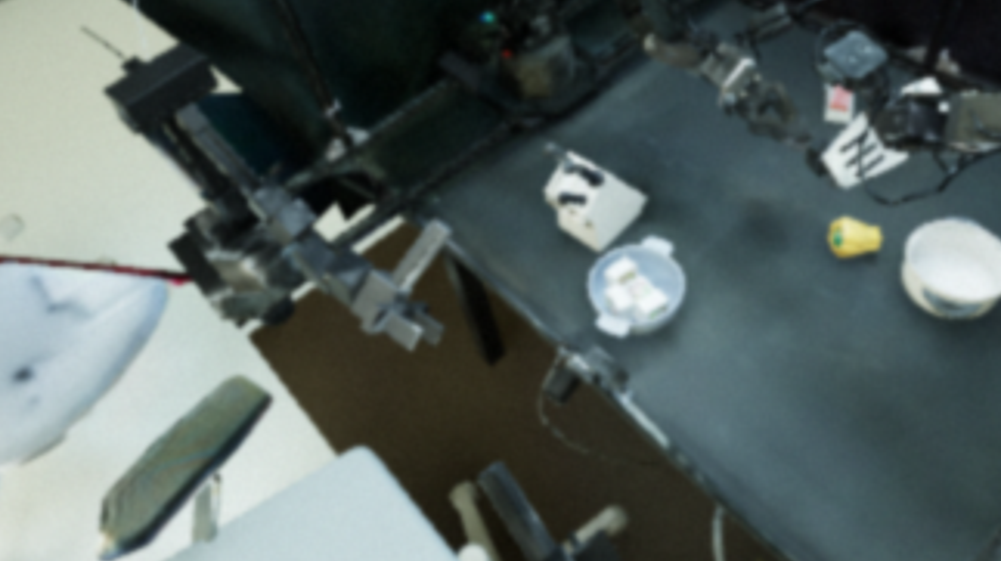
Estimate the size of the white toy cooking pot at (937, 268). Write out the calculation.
Physical size: about 12.0 cm
Opposite edges: (914, 233), (994, 302)
Size in the image = sqrt((994 - 914)^2 + (302 - 233)^2) = 106 px
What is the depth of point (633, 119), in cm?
120.4
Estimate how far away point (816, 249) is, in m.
0.989
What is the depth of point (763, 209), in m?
1.046
